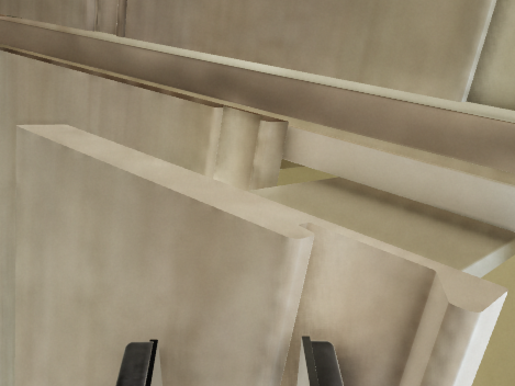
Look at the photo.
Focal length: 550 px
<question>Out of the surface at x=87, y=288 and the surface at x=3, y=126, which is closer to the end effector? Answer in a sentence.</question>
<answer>Comparing distances from the fingertips to the surface at x=87, y=288 and to the surface at x=3, y=126, the shorter one belongs to the surface at x=87, y=288.</answer>
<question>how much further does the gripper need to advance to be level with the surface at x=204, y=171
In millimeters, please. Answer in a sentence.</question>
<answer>The approach-axis offset between the TCP and the surface at x=204, y=171 is 201mm.</answer>
